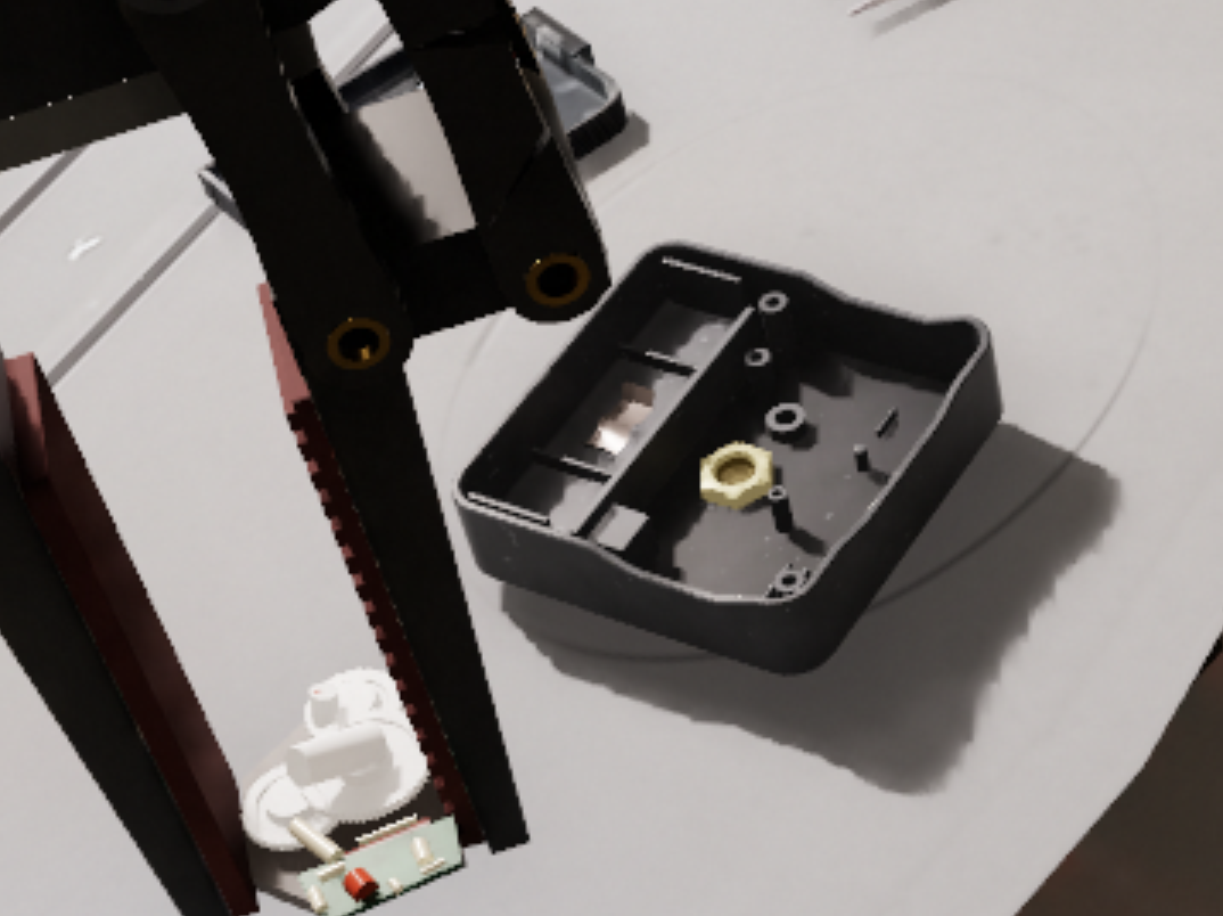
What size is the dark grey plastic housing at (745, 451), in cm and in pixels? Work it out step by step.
Physical span ≈ 5.9 cm
Endpoints: (533, 381), (931, 514)
Span in the image = √((931 - 533)² + (514 - 381)²) = 420 px
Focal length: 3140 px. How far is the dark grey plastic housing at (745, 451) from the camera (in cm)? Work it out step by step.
Depth = focal length × physical span / span in the image = 3140 × 5.9 / 420 = 44.1 cm
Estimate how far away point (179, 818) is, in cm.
33.8
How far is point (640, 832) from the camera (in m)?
0.391
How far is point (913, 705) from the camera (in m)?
0.396
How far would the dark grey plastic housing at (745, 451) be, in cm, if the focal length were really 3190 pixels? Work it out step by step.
Depth = focal length × physical span / span in the image = 3190 × 5.9 / 420 = 44.8 cm
